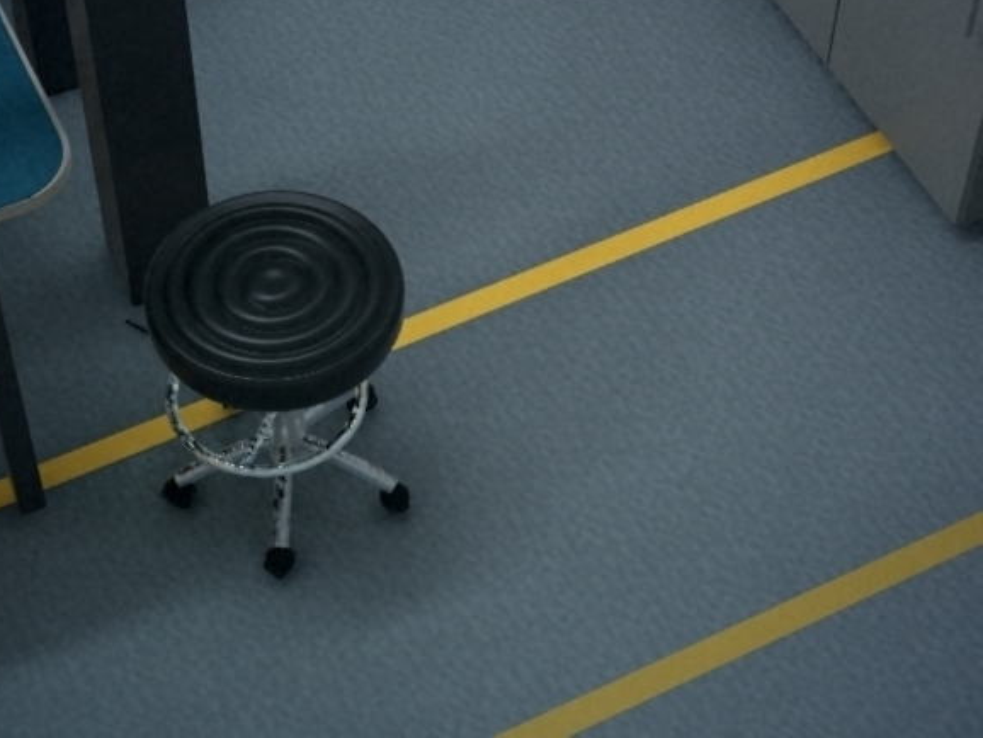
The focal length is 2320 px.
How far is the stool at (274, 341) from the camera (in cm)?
329.7
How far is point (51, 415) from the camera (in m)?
3.50
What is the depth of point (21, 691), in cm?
319.7
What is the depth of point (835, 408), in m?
3.51
